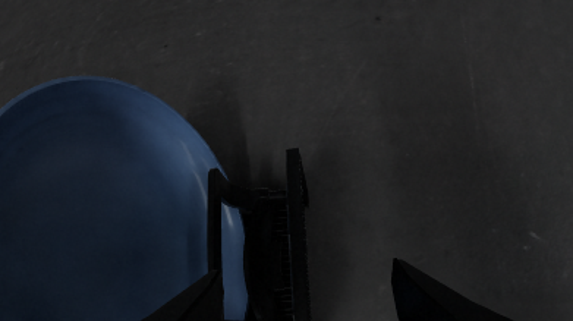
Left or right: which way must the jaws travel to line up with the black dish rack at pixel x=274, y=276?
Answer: Left
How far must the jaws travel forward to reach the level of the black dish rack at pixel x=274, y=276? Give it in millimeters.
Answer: About 113mm
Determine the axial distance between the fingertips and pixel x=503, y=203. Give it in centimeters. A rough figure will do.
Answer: About 14cm
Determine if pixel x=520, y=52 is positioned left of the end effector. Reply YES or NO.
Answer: NO
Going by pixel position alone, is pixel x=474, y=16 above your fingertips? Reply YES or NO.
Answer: YES
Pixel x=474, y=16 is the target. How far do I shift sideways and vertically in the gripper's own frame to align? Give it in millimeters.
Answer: Right: 191mm; up: 129mm
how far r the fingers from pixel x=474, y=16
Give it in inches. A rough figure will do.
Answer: About 14in
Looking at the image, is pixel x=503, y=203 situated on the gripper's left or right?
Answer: Right
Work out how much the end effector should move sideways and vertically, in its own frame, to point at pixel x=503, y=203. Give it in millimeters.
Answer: Right: 166mm; down: 33mm
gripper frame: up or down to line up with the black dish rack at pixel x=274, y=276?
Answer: Down
